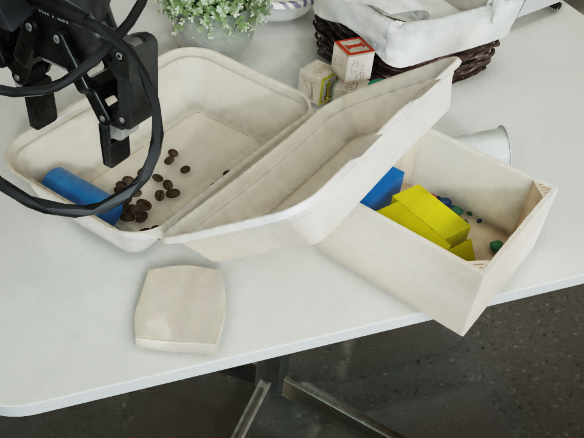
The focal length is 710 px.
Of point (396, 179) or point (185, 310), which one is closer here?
point (185, 310)

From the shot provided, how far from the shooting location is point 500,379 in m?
1.382

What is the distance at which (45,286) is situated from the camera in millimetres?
502

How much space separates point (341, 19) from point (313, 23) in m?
0.064

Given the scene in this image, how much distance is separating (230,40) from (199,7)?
50 millimetres

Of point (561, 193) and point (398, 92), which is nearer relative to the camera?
point (398, 92)

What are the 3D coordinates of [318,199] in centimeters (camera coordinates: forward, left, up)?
(38.4, -1.4, 1.0)

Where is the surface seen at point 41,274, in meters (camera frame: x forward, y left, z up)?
(0.510, 0.182, -0.040)

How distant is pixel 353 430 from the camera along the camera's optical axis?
117.5 centimetres

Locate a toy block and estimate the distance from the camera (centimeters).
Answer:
(347, 66), 67.2 centimeters

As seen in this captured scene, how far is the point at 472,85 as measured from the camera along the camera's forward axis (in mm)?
763

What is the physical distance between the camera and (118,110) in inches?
17.84

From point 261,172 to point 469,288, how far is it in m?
0.178

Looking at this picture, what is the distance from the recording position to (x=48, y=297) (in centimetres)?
49.5

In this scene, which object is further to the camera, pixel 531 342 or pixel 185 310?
pixel 531 342

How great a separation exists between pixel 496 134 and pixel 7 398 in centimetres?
43.5

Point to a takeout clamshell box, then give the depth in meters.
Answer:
(332, 168), 0.528 meters

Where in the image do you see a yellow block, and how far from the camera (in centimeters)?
(427, 212), 54.6 centimeters

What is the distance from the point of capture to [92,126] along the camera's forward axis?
601 mm

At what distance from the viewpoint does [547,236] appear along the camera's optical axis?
587mm
